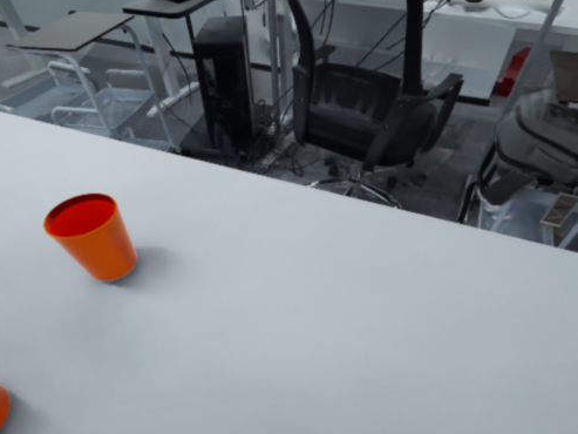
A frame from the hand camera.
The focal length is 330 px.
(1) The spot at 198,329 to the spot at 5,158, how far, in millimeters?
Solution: I get 489 mm.
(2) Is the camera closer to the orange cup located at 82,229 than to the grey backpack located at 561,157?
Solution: Yes
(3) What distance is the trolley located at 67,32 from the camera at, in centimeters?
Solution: Its depth is about 133.0 cm.
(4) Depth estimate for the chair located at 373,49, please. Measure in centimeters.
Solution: 101.3 cm or so.
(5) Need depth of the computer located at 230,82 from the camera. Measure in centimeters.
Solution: About 161.4 cm from the camera.
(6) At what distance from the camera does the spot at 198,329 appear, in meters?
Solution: Roughly 0.334 m.
